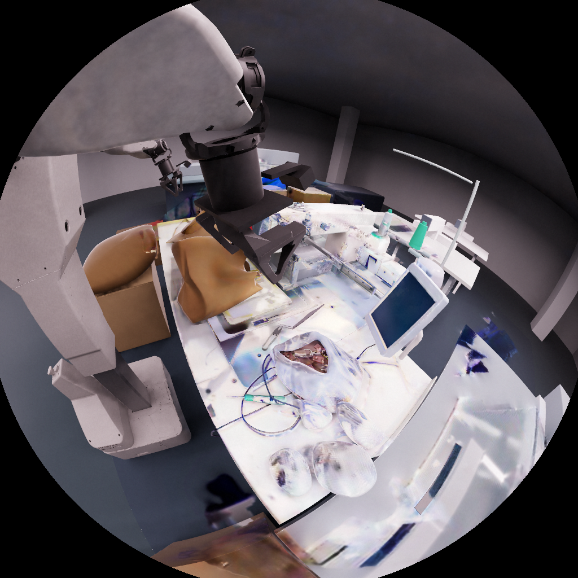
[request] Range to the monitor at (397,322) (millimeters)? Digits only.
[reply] 447
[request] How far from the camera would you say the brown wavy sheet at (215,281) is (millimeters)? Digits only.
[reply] 563
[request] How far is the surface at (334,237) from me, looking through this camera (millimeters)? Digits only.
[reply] 908
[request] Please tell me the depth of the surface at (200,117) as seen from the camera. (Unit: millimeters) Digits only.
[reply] 95
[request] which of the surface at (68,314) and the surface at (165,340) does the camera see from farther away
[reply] surface at (165,340)
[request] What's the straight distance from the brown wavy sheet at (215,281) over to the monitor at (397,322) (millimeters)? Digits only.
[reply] 490
